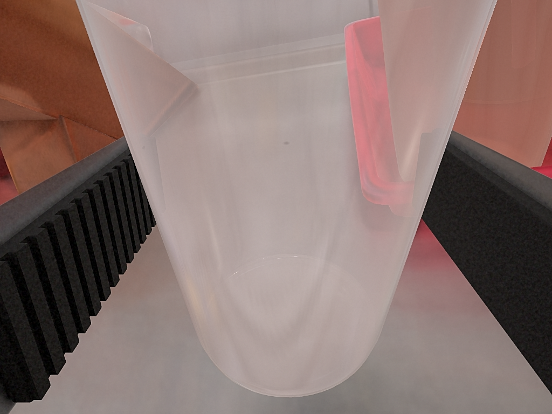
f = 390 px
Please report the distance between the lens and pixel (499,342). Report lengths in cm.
15 centimetres.
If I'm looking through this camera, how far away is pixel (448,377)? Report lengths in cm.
Roughly 14 centimetres.
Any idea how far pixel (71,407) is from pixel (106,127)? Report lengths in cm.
Approximately 22 centimetres.
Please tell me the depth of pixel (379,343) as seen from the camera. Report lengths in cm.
Its depth is about 16 centimetres.
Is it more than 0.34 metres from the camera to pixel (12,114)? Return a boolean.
false
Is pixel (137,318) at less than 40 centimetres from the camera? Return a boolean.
true
